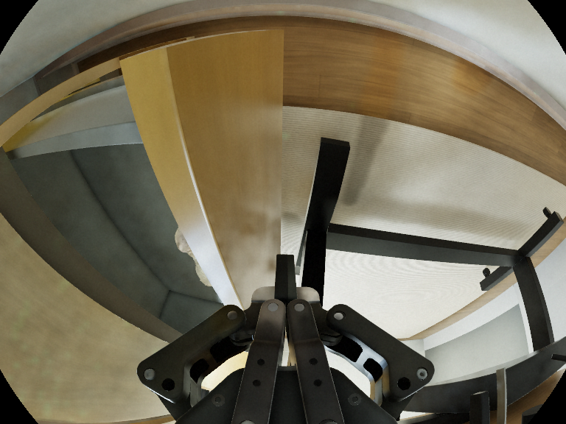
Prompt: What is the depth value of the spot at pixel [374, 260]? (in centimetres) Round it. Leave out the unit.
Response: 93

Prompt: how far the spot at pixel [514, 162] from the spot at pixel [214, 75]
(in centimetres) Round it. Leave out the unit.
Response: 89

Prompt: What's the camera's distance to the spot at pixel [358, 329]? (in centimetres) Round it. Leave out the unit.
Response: 9

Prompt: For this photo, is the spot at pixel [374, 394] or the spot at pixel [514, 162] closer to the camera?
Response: spot at pixel [374, 394]

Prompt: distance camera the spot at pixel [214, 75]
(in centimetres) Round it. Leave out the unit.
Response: 6

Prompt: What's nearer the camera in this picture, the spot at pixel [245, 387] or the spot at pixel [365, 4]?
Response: spot at pixel [245, 387]

